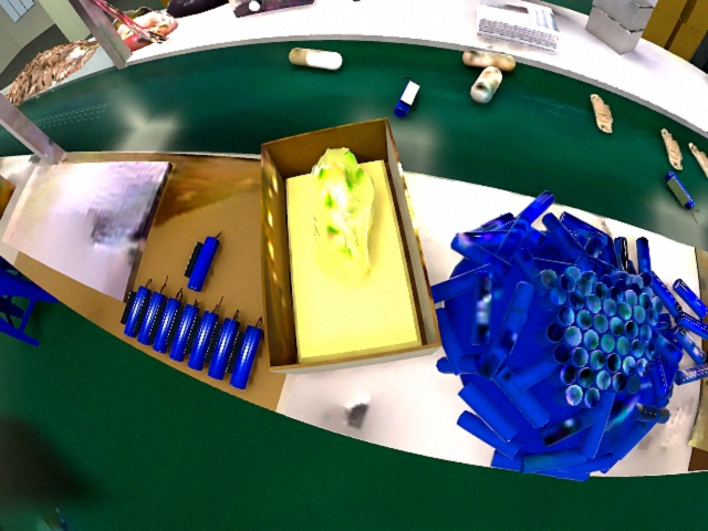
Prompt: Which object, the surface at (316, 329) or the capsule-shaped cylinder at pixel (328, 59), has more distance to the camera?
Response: the capsule-shaped cylinder at pixel (328, 59)

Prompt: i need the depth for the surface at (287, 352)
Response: 30 centimeters

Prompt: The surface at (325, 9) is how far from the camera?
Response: 57 centimeters

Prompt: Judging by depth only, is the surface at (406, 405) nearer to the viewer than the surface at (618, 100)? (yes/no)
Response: yes

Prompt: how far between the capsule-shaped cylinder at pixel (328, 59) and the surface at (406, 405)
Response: 51 centimeters

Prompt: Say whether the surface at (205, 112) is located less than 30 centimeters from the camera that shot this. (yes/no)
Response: no

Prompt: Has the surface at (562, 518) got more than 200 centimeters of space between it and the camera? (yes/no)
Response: no

